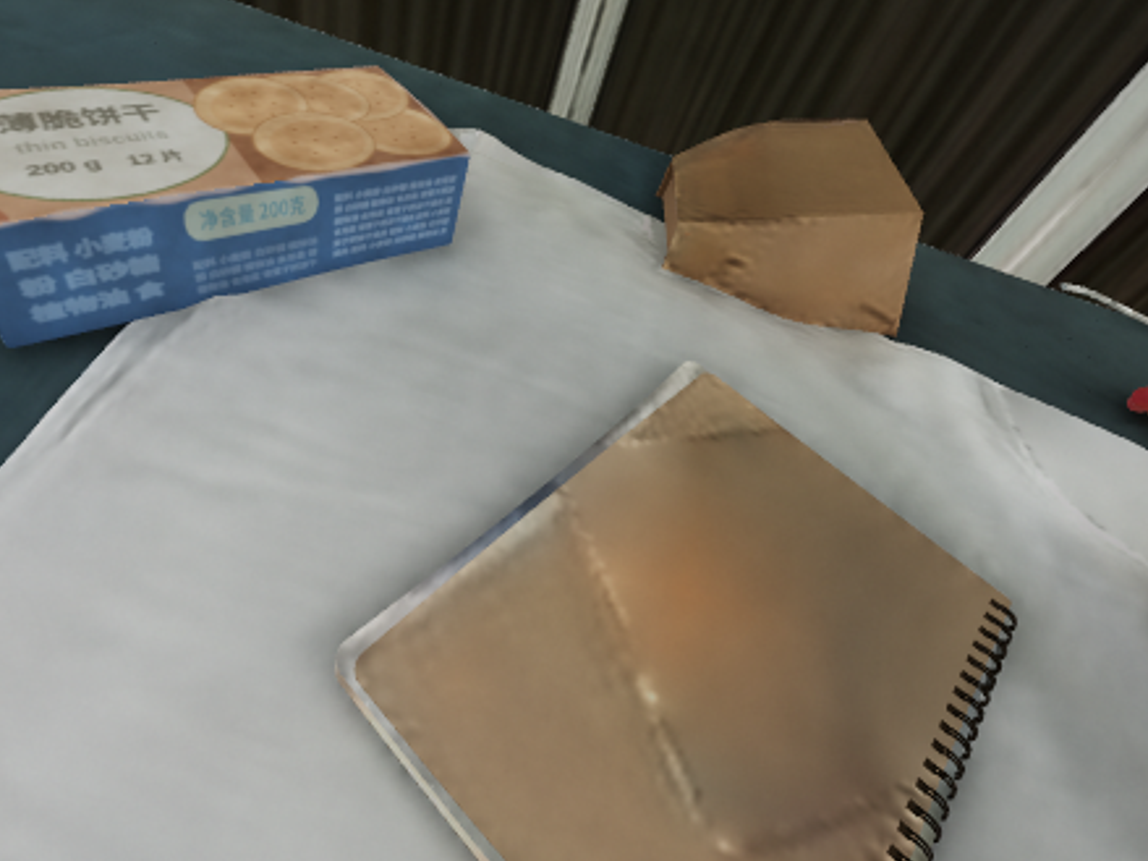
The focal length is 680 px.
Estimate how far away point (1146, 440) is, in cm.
38.2
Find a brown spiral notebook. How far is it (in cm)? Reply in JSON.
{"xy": [775, 747], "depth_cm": 20.5}
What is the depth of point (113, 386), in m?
0.246
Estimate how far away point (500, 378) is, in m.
0.295
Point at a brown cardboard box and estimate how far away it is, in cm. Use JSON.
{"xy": [830, 187], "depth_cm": 37.6}
